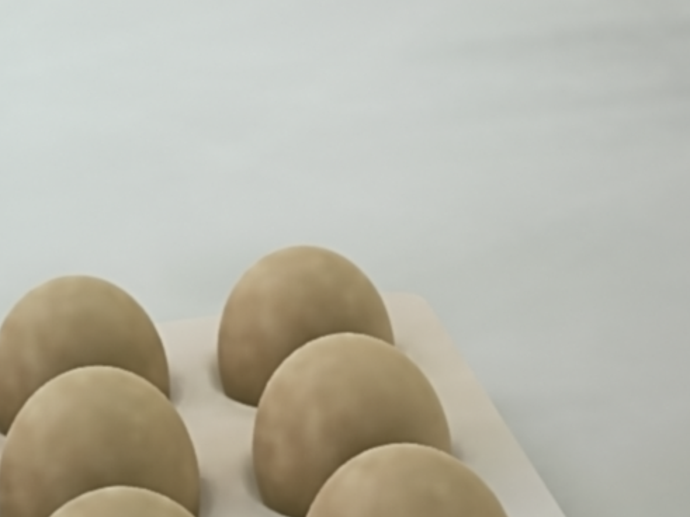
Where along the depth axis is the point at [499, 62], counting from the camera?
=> 0.733 m
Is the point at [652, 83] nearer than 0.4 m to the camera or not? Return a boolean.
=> false
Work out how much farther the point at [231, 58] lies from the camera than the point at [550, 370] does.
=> 0.282 m
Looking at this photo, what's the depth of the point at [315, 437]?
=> 0.358 m
